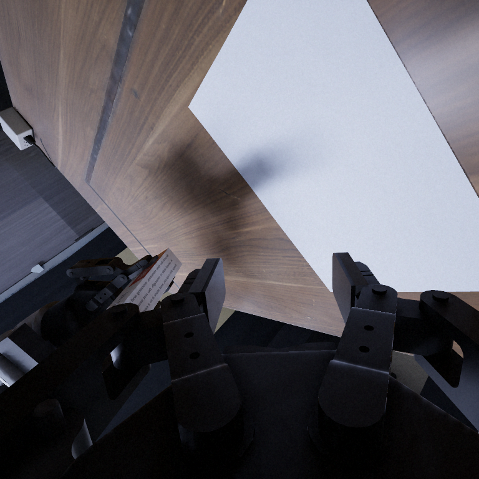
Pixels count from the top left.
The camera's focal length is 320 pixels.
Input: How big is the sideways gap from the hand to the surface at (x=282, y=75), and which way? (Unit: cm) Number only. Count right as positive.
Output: 0.4
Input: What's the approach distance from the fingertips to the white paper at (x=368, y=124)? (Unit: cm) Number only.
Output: 9.8
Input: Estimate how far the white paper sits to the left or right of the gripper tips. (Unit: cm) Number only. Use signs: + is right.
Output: 6.4
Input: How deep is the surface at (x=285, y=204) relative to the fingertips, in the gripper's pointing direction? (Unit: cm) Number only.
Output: 20.2
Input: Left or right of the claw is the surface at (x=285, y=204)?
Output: right
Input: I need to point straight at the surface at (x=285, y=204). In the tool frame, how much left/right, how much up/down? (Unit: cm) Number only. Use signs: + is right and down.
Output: (1.1, 1.1)
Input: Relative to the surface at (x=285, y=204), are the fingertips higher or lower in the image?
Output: lower
